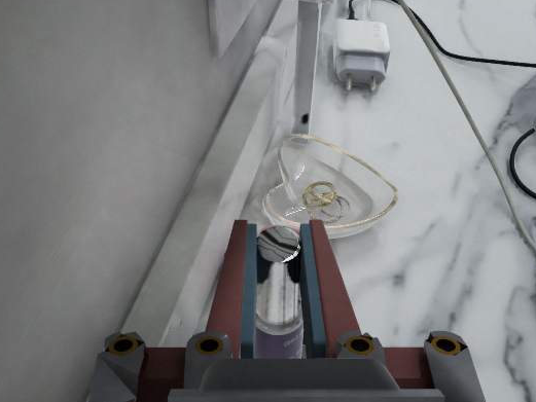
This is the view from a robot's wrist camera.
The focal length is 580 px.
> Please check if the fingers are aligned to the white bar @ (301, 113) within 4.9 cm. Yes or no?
Yes
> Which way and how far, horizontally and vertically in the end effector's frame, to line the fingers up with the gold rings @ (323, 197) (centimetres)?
Right by 3 cm, down by 6 cm
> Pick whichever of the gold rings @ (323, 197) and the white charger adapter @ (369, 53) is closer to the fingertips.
The gold rings
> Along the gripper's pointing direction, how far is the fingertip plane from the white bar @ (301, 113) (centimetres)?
24 cm
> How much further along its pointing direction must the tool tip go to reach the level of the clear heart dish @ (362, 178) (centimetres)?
19 cm
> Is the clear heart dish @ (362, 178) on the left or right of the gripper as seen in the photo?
Right
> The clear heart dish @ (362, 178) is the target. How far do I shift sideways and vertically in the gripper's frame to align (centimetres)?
Right by 6 cm, down by 6 cm
